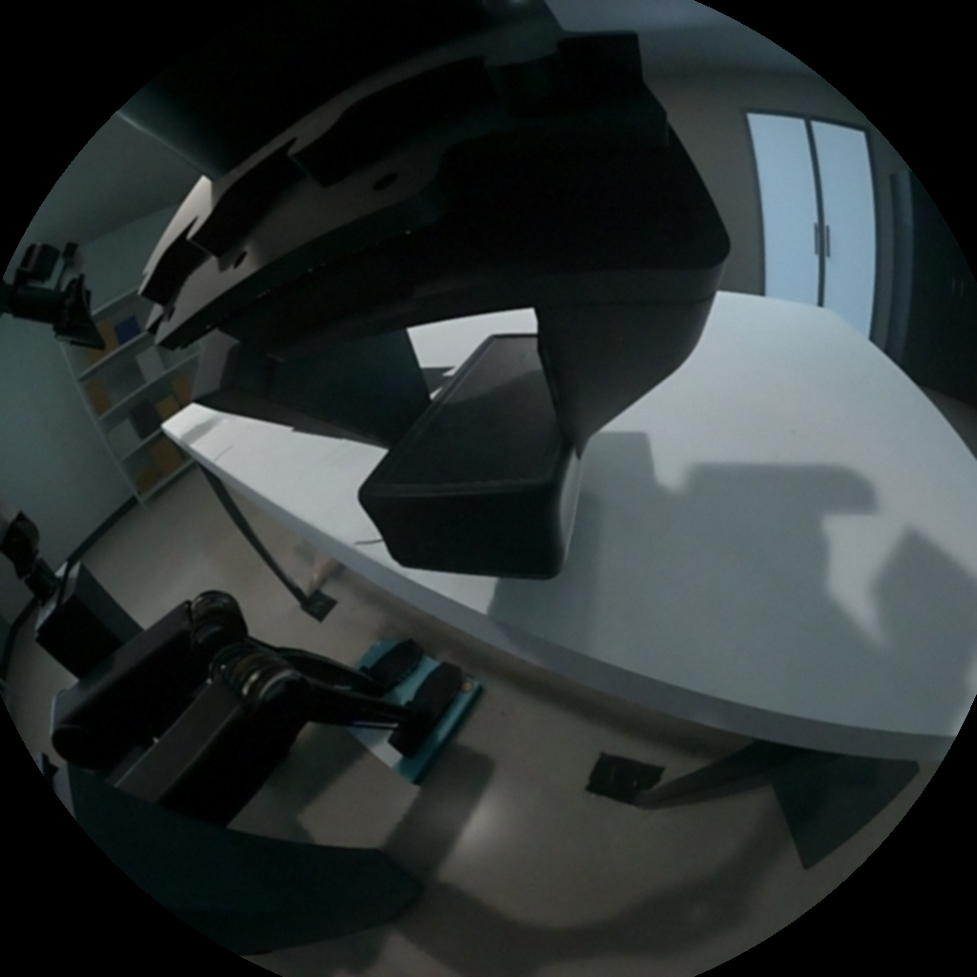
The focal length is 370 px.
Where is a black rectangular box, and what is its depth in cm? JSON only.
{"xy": [430, 507], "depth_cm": 7.9}
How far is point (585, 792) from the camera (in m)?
0.56
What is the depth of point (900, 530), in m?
0.09
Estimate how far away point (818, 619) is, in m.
0.08
